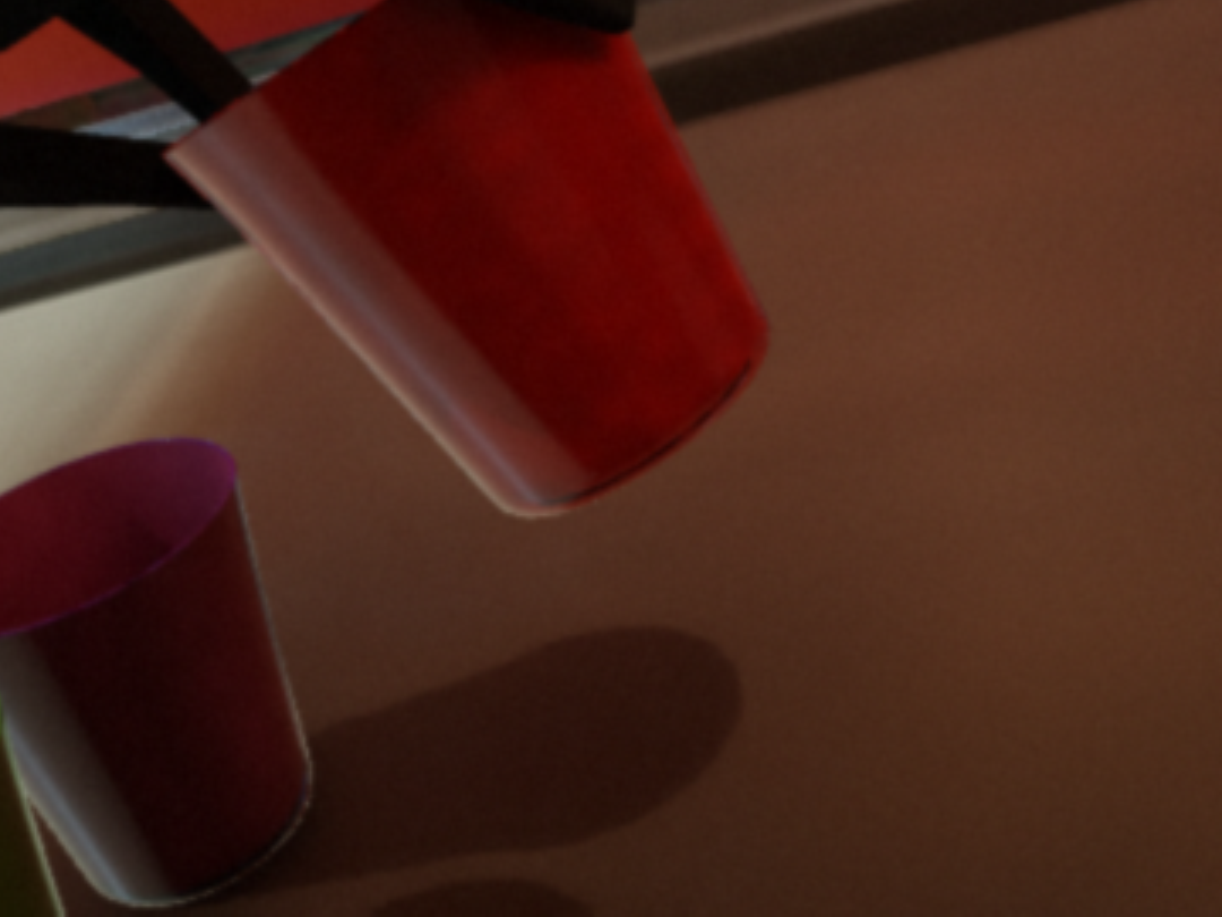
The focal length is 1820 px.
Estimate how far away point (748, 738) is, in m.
0.390
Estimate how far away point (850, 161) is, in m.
0.684
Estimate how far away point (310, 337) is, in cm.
68.9
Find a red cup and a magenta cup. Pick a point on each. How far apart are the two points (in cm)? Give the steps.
Red cup: at (561, 324), depth ≈ 27.0 cm
Magenta cup: at (76, 623), depth ≈ 35.7 cm
Offset across the image ≈ 11.3 cm
Depth offset = 35.7 - 27.0 = 8.7 cm
Total distance = √(offset across the image² + depth offset²) = √(11.3² + 8.7²) = 14.3 cm
